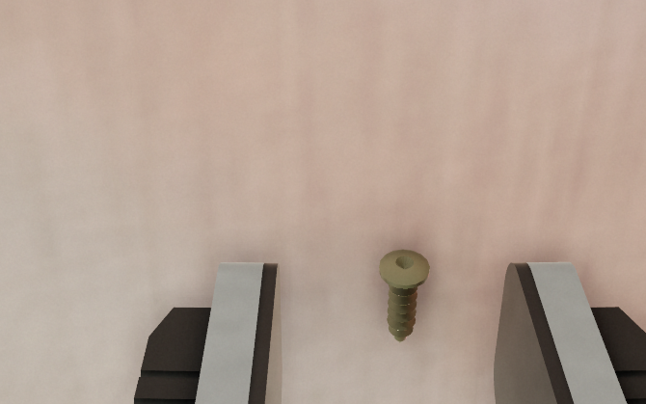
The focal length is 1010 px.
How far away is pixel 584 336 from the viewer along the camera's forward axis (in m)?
0.10

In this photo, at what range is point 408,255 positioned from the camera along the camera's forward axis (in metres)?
0.12

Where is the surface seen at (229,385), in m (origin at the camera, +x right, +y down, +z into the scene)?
(-0.009, 0.018, 0.097)

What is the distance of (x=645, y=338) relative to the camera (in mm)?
109

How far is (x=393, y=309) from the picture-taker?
0.413ft

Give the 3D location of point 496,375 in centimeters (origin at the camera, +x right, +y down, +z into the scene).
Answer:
(2.1, 2.2, 12.5)

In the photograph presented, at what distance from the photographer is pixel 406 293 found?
4.85 inches

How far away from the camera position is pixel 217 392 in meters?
0.10

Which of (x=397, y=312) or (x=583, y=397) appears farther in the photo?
(x=397, y=312)

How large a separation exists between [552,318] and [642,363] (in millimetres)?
11

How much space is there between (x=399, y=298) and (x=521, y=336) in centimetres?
1.9

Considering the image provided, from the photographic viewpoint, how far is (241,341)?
102mm

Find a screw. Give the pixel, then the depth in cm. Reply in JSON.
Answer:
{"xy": [403, 301], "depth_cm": 12.4}

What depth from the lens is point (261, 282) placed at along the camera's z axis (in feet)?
0.36
